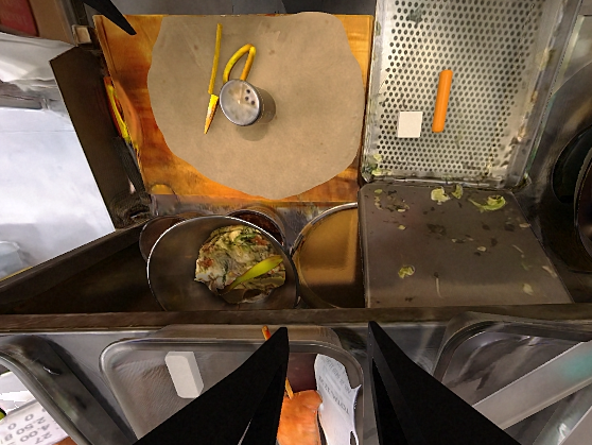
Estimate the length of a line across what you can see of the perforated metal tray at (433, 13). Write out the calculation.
Real size ≈ 31.2 cm
Edges: (372, 49), (560, 65)
Size in pixels = √((560 − 372)² + (65 − 49)²) = 189 px
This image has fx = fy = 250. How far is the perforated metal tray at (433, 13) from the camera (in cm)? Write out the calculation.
Distance = focal length × real size / size in pixels = 250 × 31.2 / 189 = 41.3 cm
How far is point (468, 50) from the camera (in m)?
0.429
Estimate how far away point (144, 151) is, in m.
0.534
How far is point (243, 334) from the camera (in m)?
0.212
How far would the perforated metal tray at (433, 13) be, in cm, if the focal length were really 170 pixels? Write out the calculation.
Distance = focal length × real size / size in pixels = 170 × 31.2 / 189 = 28.1 cm
